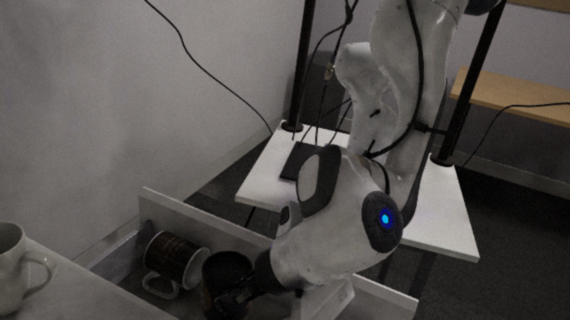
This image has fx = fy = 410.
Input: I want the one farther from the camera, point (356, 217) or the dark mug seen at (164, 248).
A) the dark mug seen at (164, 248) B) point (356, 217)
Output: A
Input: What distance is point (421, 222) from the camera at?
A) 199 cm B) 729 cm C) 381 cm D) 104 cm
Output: D
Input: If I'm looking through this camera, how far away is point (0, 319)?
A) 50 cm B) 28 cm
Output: A
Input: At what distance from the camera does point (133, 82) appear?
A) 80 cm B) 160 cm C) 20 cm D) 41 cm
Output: B
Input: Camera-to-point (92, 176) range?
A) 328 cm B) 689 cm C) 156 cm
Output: C
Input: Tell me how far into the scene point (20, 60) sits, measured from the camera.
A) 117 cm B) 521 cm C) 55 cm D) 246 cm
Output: A
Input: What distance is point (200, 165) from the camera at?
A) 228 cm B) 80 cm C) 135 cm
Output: A
